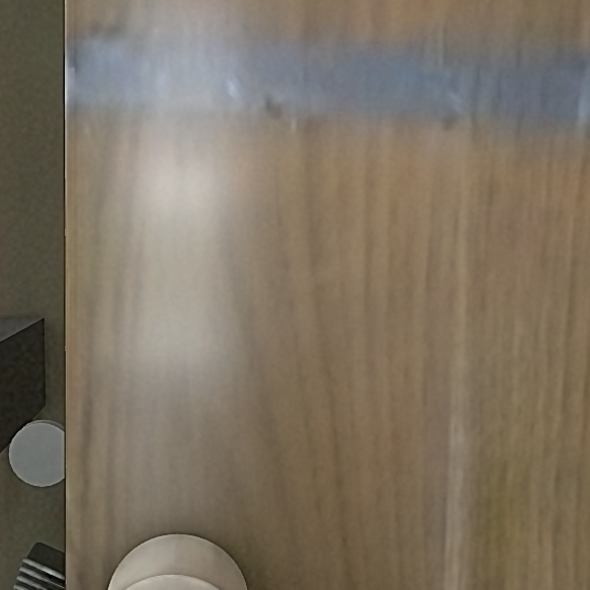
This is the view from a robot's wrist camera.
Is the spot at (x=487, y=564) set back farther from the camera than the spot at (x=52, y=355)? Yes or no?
no
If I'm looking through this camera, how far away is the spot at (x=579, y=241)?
It's roughly 19.2 centimeters from the lens.
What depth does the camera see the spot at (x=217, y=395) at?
18.6 centimeters, roughly.
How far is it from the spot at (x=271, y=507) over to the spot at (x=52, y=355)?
Close to 92.2 centimeters.
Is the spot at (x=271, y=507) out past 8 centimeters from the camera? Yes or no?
yes
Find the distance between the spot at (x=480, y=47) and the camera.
Roughly 18.3 centimeters.
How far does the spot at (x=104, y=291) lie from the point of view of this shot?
17.9 centimeters, roughly.
